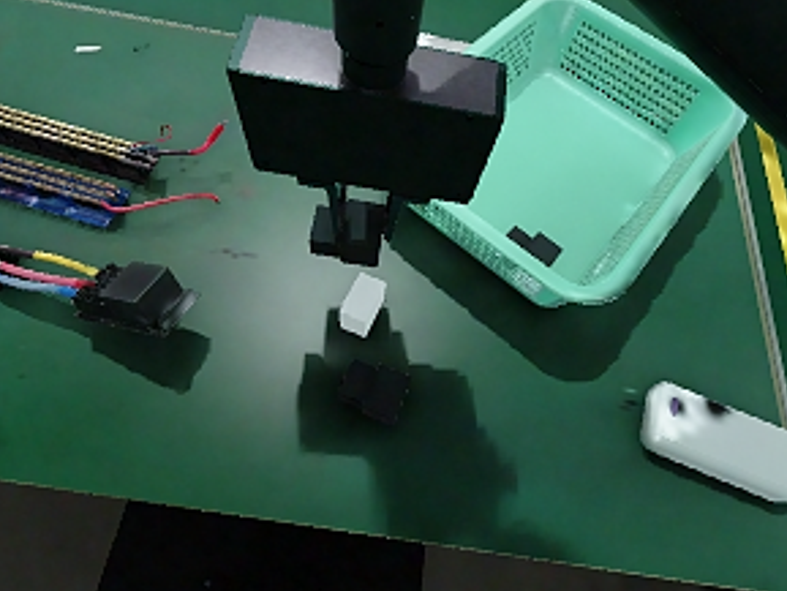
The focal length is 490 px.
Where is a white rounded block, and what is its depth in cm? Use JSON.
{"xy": [731, 448], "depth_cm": 48.9}
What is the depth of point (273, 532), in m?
0.765
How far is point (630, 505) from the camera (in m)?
0.485
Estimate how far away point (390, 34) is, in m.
0.230
